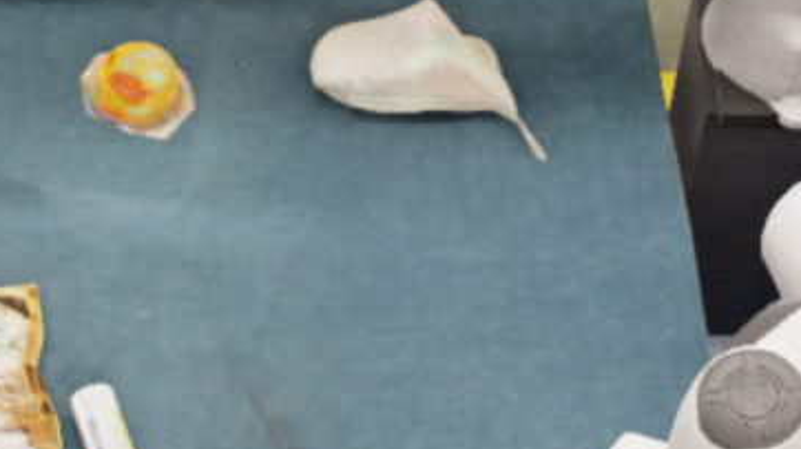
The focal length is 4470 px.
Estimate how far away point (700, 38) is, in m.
3.800
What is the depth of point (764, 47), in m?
3.702
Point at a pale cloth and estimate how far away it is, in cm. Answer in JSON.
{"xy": [399, 60], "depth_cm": 373.5}
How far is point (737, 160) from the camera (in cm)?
380.5
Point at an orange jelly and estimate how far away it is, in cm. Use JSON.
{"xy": [136, 82], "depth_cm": 371.8}
